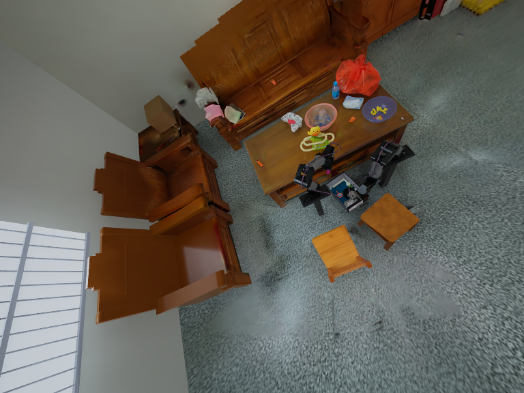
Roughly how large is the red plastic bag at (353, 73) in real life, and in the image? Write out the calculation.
True size ≈ 36.4 cm
Edges: (343, 61), (371, 95)
Size in pixels = sqrt((371 - 343)^2 + (95 - 61)^2) = 44 px
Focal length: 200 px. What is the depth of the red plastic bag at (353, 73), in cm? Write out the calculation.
Depth = focal length * true size / size in pixels = 200 * 36.4 / 44 = 165.5 cm
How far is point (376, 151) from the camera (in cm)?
112.9
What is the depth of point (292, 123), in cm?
176.6
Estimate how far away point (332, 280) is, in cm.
118.3
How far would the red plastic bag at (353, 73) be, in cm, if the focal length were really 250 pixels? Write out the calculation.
Depth = focal length * true size / size in pixels = 250 * 36.4 / 44 = 206.8 cm
